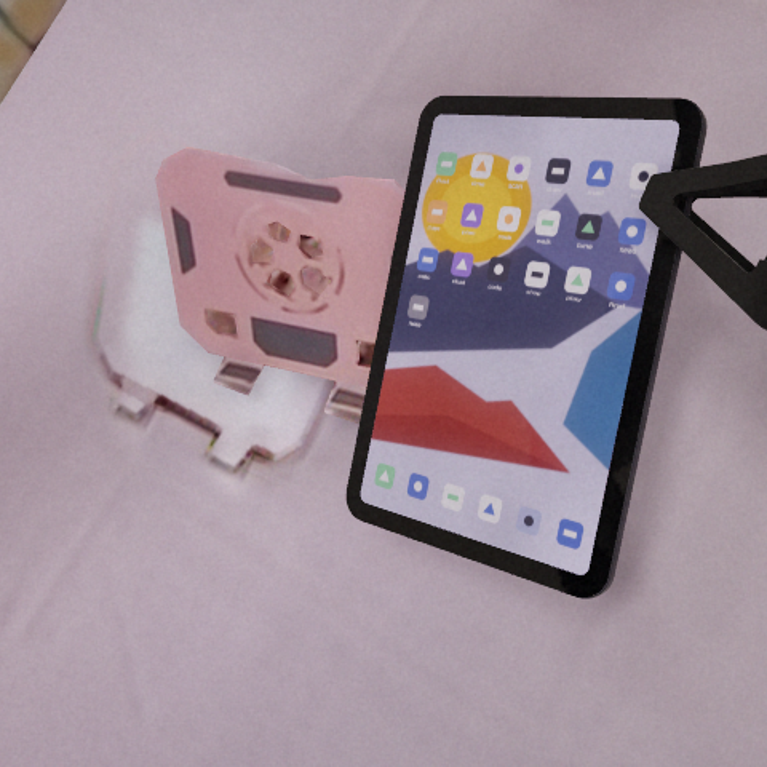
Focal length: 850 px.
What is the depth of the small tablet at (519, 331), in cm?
36.3
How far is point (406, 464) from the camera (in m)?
0.392
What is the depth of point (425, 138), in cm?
40.1
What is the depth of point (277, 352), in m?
0.487
